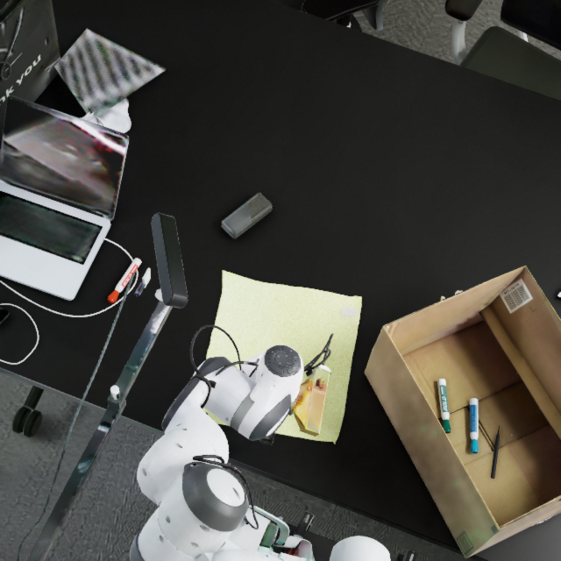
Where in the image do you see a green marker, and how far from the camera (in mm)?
(443, 391), 2305 mm

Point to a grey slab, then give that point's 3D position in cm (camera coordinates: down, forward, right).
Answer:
(234, 226), at (-12.7, 245.4, -10.9)

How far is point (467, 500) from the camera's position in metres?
2.026

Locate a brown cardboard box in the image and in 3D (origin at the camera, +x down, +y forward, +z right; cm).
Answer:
(457, 337), at (13.0, 238.8, 40.6)

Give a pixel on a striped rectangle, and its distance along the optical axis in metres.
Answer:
(95, 60), 2.655 metres

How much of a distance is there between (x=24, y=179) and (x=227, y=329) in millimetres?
608

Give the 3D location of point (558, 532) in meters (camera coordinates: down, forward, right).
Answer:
(0.536, 2.206, 0.591)

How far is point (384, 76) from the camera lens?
2.732 metres

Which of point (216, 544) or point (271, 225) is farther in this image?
point (271, 225)

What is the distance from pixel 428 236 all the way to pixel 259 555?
3.820ft

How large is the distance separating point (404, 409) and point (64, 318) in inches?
31.05

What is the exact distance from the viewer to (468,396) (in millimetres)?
2321

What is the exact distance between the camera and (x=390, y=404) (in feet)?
7.369

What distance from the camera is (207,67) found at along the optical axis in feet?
8.863

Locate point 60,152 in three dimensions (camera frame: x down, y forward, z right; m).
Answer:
(-0.298, 2.409, -0.512)

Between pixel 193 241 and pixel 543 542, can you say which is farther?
pixel 193 241

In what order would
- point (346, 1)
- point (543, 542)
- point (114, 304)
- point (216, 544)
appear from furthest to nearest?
point (346, 1), point (114, 304), point (543, 542), point (216, 544)

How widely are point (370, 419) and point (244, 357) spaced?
31.3 centimetres

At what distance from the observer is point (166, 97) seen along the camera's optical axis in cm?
264.6

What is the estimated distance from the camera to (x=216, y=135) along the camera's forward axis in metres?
2.605

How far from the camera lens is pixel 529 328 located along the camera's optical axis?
221.5cm

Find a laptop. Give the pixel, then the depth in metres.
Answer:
(72, 221), 2.444 metres
